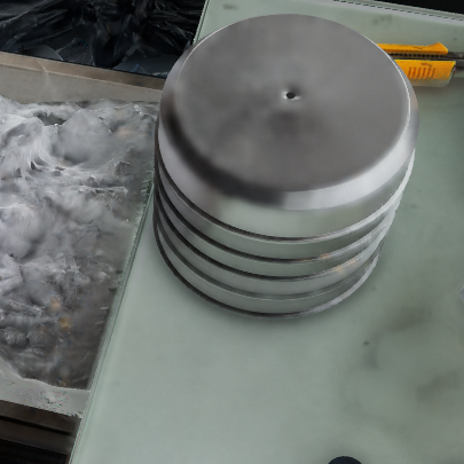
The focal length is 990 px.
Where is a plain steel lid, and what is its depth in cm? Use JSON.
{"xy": [346, 126], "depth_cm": 55.8}
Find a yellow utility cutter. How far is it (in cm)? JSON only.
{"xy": [409, 60], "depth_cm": 72.5}
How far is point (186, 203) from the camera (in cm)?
58.0
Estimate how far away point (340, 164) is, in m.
0.545
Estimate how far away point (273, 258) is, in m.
0.582
